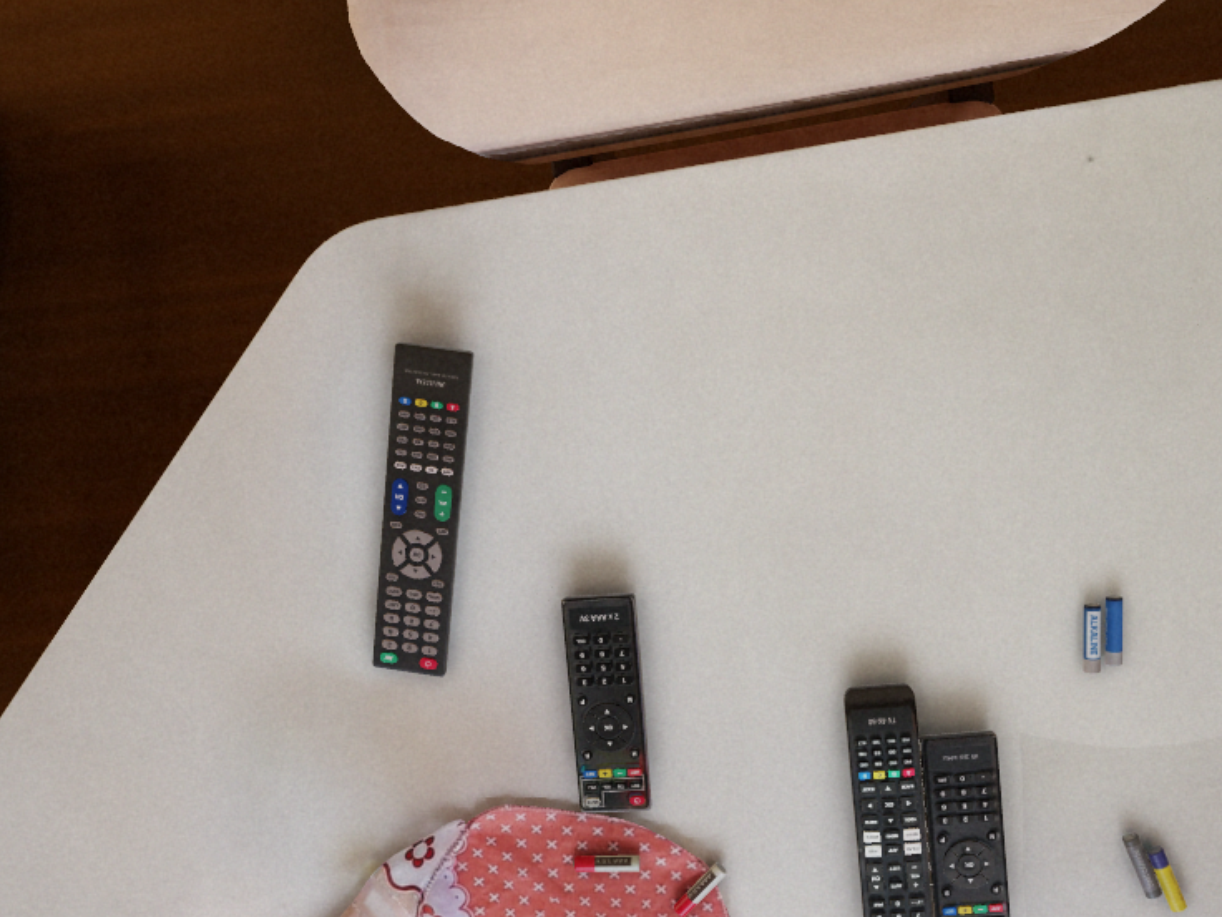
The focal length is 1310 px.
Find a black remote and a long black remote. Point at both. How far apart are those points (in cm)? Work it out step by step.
Black remote: pixel (890, 716), depth ≈ 81.6 cm
Long black remote: pixel (434, 426), depth ≈ 81.1 cm
Gap across the image ≈ 33.7 cm
Depth gap = 81.6 − 81.1 = 0.5 cm
Distance = √(gap across the image² + depth gap²) = √(33.7² + 0.5²) = 33.7 cm
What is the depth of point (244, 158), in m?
1.586
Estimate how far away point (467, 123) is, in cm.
68.5
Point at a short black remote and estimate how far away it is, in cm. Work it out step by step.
Pixel: (970, 783)
Edges: (928, 843), (1004, 837)
Size in pixels = √((1004 − 928)² + (843 − 837)²) = 76 px
True size ≈ 4.7 cm
Distance = focal length × true size / size in pixels = 1310 × 4.7 / 76 = 81.0 cm
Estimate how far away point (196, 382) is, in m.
1.646
